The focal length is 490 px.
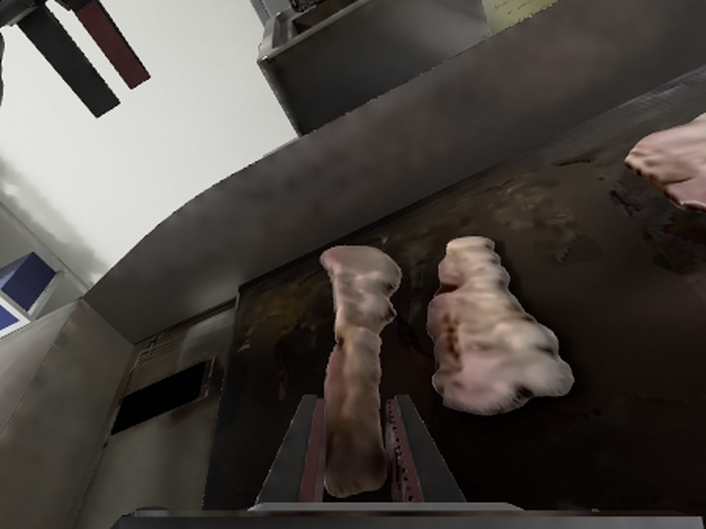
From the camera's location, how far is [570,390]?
0.182m

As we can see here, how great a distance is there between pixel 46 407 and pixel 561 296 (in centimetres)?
29.4

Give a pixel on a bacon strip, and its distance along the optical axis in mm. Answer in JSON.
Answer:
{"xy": [351, 403], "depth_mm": 176}

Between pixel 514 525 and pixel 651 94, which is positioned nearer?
pixel 514 525

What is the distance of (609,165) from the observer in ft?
0.908

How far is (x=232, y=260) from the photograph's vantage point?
354 mm

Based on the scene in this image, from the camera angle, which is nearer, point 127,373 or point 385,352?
point 385,352

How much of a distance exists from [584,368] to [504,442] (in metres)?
0.042

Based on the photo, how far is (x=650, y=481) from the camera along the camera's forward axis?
0.147 metres

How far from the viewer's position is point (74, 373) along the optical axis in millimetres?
321

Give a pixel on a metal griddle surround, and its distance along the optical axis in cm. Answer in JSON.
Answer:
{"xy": [382, 168], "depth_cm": 32.8}

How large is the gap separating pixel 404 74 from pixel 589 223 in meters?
0.488

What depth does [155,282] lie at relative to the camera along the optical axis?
35.8 centimetres

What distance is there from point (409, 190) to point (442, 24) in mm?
408

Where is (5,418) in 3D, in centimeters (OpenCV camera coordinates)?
(-19.3, 8.8, 26.7)

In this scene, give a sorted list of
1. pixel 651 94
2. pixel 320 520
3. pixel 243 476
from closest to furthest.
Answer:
pixel 320 520, pixel 243 476, pixel 651 94

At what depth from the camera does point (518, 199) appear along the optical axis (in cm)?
29.0

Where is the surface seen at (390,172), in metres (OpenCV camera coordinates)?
(0.025, -0.058, 0.330)

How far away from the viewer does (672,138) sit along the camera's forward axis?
10.07 inches
